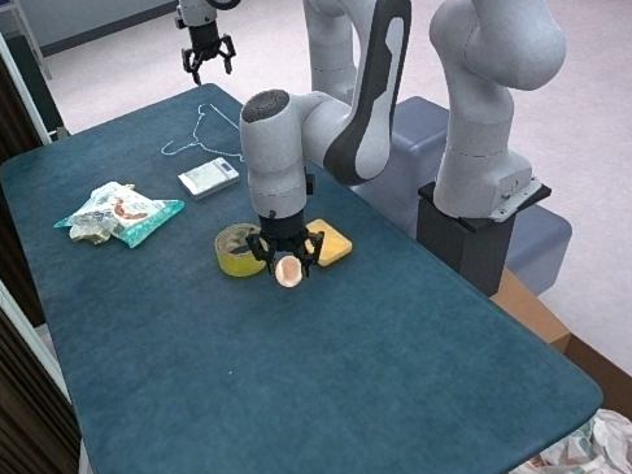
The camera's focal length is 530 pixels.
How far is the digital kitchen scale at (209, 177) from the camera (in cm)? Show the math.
Real span ≈ 12.9 cm
Edge pixels: (185, 189), (232, 167)
Apparent span = sqrt((232 - 185)^2 + (189 - 167)^2) = 52 px
Depth = focal length * real span / apparent span = 530 * 12.9 / 52 = 131.5 cm
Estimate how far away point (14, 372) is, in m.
1.29
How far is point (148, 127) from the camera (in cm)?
156.6
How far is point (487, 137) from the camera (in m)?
0.96
